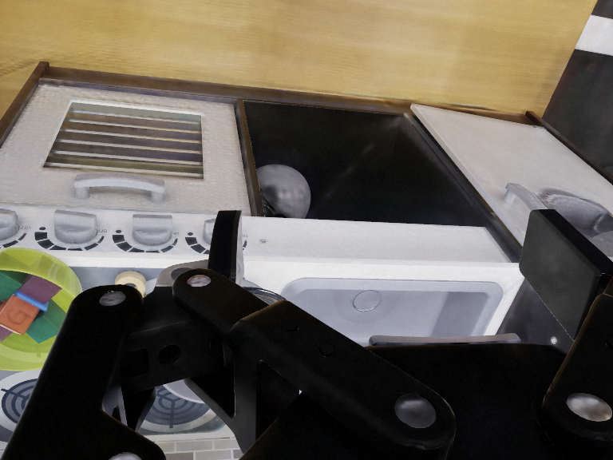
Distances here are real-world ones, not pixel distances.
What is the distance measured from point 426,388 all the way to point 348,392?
12mm

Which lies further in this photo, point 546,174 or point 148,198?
point 546,174

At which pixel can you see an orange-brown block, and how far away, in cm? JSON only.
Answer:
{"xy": [17, 320], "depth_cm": 45.3}

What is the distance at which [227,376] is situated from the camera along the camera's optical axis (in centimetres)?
12.1

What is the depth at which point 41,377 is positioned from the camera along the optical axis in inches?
3.47

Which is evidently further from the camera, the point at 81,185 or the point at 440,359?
the point at 81,185

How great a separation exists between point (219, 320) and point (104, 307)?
23 mm

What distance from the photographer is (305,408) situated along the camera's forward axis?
8.7 cm

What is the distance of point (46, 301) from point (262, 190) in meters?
0.476

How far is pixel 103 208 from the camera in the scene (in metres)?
0.578

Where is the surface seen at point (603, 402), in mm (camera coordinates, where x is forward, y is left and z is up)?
(80, -44, -26)

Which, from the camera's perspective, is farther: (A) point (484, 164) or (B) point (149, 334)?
(A) point (484, 164)

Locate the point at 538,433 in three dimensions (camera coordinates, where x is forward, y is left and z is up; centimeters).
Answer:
(8.1, -3.5, -3.1)

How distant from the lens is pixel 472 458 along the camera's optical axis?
0.251 ft

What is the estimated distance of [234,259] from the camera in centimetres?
13.0

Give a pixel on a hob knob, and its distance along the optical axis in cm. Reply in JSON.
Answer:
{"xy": [143, 228], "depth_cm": 53.6}

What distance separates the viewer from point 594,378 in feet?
0.278

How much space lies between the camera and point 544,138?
965 millimetres

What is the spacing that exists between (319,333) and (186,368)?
3.9 centimetres
